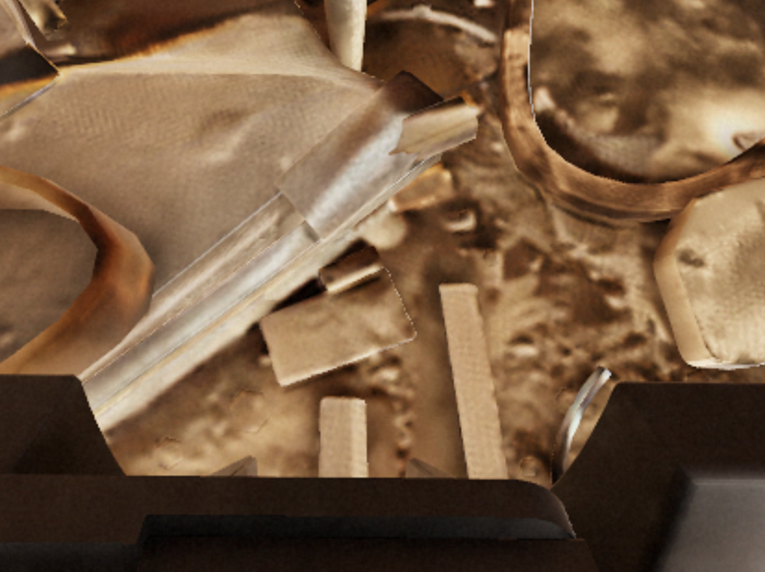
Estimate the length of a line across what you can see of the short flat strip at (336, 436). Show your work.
Real span ≈ 1.6 cm
Opposite edges: (318, 436), (366, 436)
Span in the image = 366 − 318 = 48 px
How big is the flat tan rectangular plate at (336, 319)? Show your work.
Real span ≈ 5.1 cm
Opposite edges: (268, 354), (401, 302)
Span in the image = √((401 − 268)² + (354 − 302)²) = 143 px
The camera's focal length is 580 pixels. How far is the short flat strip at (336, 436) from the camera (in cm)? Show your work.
Depth = focal length × real span / span in the image = 580 × 1.6 / 48 = 19.3 cm
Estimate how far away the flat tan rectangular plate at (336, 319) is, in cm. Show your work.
Depth = focal length × real span / span in the image = 580 × 5.1 / 143 = 20.7 cm
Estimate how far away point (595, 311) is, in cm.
21.5
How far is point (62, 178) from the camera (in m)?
0.16
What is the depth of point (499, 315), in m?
0.21
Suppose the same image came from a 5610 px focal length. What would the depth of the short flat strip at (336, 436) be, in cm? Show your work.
Depth = focal length × real span / span in the image = 5610 × 1.6 / 48 = 187.0 cm
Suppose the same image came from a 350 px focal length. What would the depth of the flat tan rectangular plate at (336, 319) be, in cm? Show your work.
Depth = focal length × real span / span in the image = 350 × 5.1 / 143 = 12.5 cm
